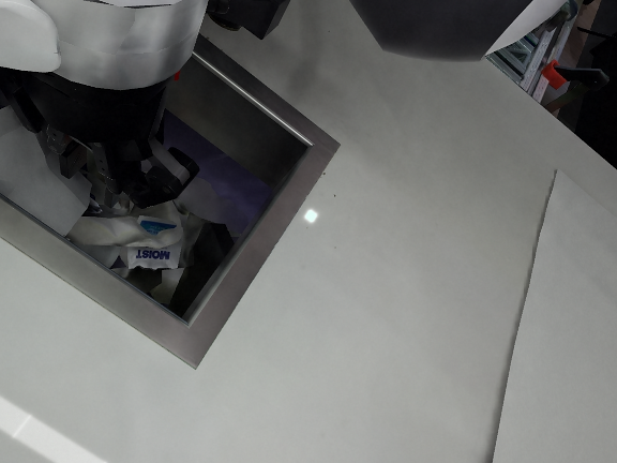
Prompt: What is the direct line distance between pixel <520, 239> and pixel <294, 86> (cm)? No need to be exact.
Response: 22 centimeters

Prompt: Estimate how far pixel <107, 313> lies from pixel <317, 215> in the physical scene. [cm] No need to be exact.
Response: 15 centimeters

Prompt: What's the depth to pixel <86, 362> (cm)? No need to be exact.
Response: 21 centimeters

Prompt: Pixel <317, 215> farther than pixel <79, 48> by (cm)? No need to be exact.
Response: 14 centimeters

